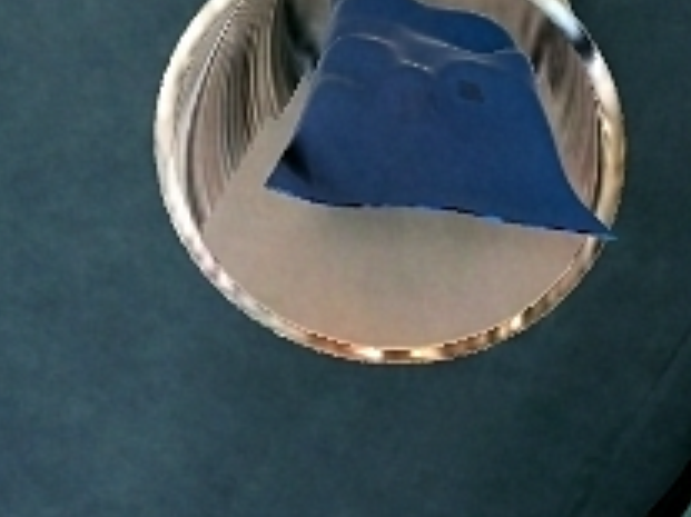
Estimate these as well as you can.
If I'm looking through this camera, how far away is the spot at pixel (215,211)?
29.6 cm

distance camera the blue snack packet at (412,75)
28.2 cm

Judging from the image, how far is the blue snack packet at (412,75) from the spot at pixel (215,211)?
4.3 cm

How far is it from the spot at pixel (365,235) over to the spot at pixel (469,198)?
5.5 cm

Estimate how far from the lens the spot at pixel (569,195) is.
27.2 cm

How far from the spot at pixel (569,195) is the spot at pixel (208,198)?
6.4 cm

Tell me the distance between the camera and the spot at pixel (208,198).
29.5 cm

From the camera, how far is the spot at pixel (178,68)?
27.3 cm

